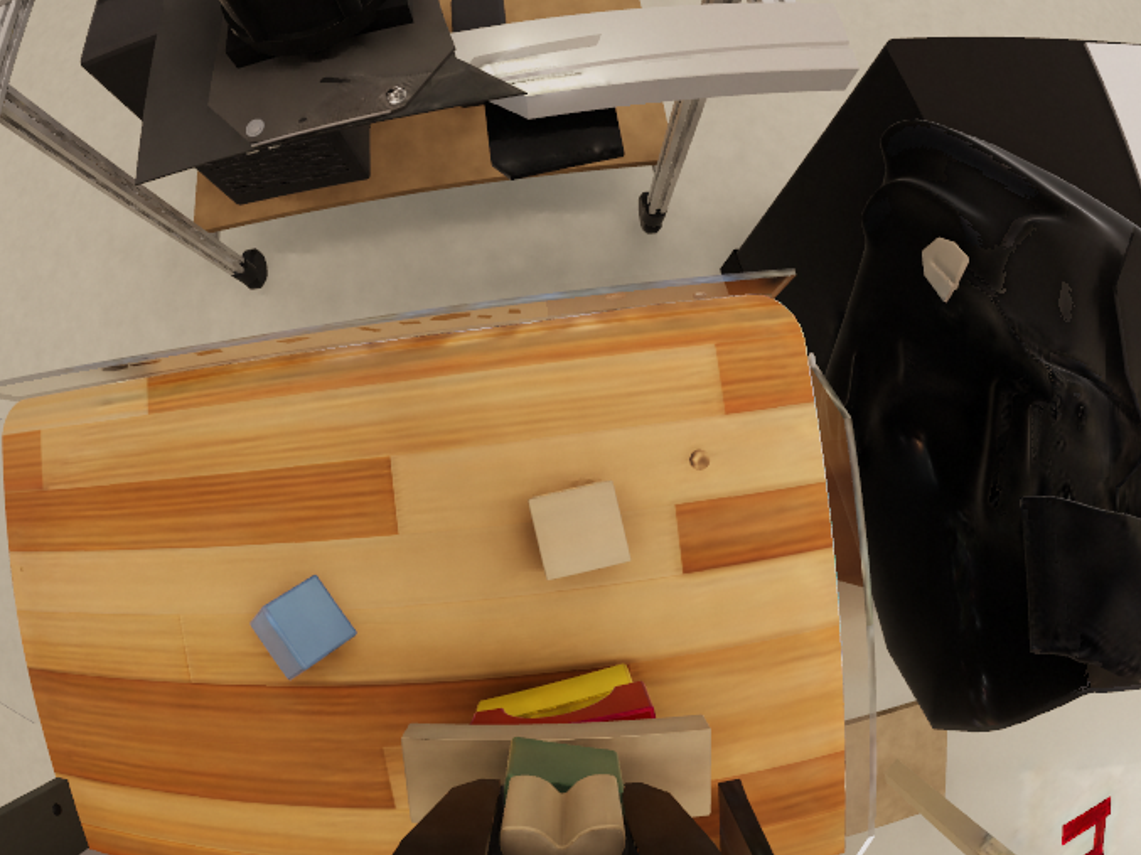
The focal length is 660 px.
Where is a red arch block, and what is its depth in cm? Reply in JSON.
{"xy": [641, 707], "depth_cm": 18.4}
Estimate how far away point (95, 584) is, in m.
0.245
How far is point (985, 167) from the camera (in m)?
0.292
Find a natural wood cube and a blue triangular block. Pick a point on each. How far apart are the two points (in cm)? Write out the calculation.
Natural wood cube: at (570, 520), depth: about 22.1 cm
Blue triangular block: at (292, 623), depth: about 22.9 cm
Difference in the image plane: about 11.6 cm
Depth difference = 22.9 - 22.1 = 0.8 cm
Total distance = sqrt(difference in the image plane^2 + depth difference^2) = sqrt(11.6^2 + 0.8^2) = 11.6 cm
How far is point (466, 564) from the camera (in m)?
0.248
